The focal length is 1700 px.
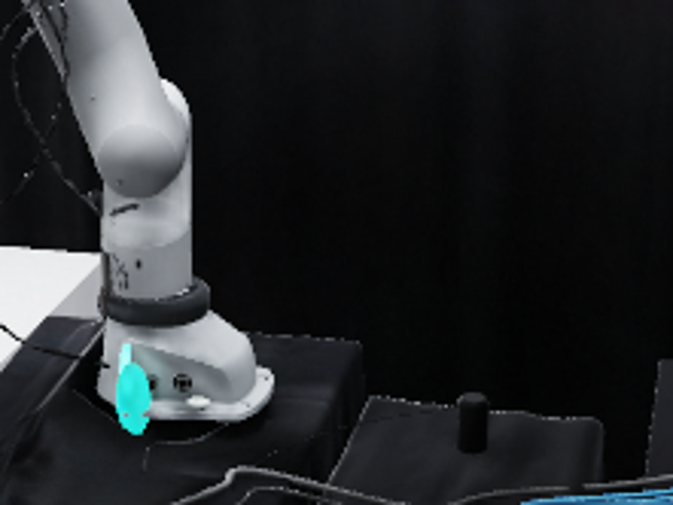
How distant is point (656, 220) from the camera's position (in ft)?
9.056

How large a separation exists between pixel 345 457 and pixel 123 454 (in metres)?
0.307

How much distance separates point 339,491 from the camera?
2018mm

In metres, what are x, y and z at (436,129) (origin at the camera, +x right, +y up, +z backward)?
(0.165, 0.204, -2.820)

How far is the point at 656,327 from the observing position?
282.2 cm

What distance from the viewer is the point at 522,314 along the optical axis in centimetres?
288.7

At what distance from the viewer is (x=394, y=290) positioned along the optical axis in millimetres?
2938

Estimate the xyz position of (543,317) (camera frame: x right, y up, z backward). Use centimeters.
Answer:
(34.5, -10.9, -289.6)

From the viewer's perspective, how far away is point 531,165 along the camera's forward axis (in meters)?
2.797

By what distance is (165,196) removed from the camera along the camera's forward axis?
6.841 feet

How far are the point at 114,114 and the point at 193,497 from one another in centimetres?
44.6

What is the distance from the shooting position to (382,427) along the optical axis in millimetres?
2265

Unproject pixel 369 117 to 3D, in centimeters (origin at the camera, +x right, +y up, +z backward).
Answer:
(5.5, 22.5, -283.5)

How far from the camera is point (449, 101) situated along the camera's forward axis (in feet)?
9.170

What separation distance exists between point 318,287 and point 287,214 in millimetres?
150
